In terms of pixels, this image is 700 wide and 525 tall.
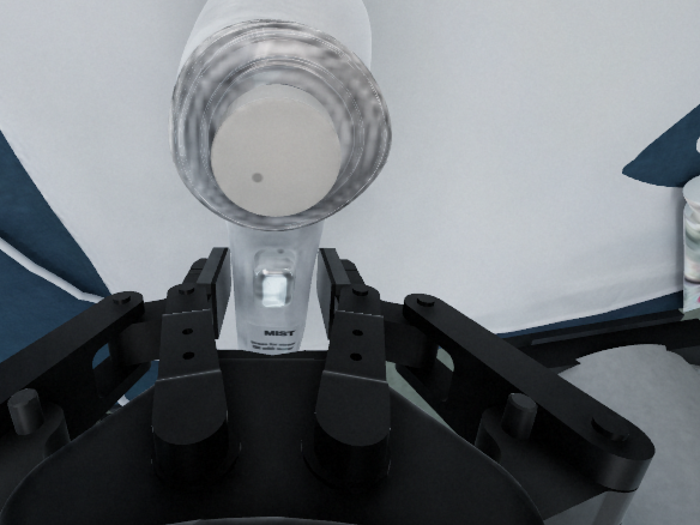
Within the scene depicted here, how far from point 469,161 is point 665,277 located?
0.245m

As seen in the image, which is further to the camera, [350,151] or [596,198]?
[596,198]

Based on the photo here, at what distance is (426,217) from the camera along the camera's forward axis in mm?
281

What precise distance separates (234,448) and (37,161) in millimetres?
234

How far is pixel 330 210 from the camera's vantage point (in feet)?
0.325

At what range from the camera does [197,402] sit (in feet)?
0.192

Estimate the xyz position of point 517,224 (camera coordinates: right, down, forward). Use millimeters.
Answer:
(116, -31, 306)

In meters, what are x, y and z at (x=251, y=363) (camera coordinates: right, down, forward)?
(-0.024, 0.023, 0.082)

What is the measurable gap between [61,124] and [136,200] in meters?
0.063

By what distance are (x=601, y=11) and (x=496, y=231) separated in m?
0.145

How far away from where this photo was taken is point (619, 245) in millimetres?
345

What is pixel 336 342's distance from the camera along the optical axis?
0.275ft

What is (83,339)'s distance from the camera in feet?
0.256

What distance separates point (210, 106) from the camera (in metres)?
0.072

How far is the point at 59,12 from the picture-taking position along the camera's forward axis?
0.139m

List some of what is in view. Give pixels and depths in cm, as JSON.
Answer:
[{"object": "white handheld steamer", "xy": [266, 137], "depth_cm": 7.3}]

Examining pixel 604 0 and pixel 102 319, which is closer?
pixel 102 319

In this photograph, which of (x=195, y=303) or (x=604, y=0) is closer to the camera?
(x=195, y=303)
